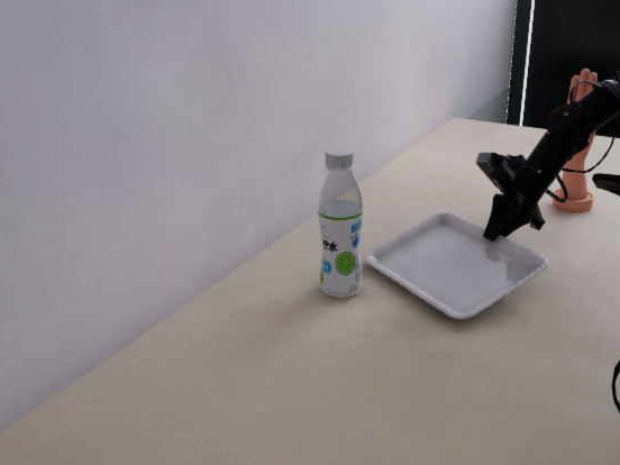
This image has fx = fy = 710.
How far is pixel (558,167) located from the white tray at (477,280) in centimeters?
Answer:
23.8 cm
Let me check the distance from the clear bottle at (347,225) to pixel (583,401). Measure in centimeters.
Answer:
40.2 cm
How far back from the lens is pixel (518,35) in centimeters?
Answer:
235.2 cm
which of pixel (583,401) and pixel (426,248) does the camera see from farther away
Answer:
pixel (426,248)
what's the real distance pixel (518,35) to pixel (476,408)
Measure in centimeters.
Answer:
181.2 cm
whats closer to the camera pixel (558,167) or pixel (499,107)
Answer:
pixel (558,167)
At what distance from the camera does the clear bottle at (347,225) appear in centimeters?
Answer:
104.2 cm
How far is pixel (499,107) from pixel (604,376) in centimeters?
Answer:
162.9 cm
